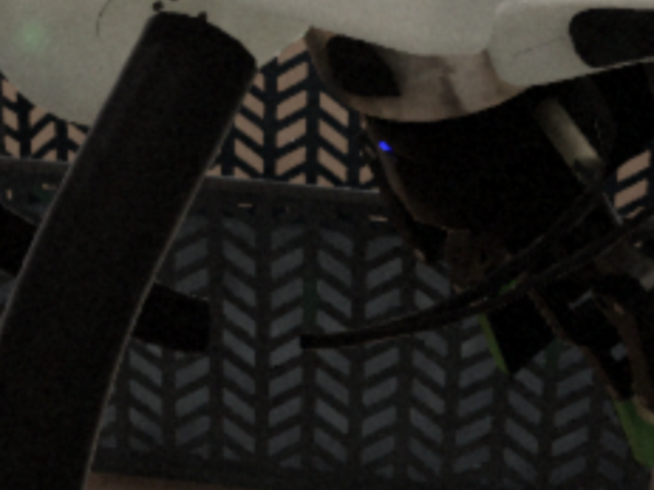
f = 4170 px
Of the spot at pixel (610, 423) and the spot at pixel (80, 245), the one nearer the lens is the spot at pixel (80, 245).
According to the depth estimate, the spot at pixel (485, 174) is 50.6 inches from the camera.
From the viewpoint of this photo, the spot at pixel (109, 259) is 23.1 inches away.
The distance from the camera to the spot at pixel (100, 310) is 23.0 inches.
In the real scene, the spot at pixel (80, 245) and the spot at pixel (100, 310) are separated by 0.4 inches, point to point.
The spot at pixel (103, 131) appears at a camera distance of 23.4 inches.
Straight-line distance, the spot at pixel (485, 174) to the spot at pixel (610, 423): 9.1 inches.
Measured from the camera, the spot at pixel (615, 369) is 53.0 inches away.
